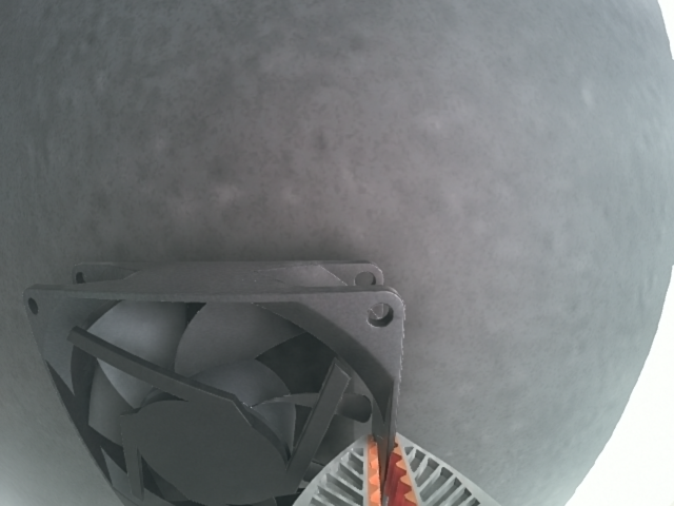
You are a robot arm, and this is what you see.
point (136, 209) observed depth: 8.3 cm
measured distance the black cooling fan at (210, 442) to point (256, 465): 1.2 cm
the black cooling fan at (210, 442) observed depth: 6.0 cm
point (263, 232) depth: 8.5 cm
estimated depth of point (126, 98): 7.4 cm
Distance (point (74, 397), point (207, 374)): 4.8 cm
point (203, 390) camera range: 5.7 cm
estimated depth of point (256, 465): 6.2 cm
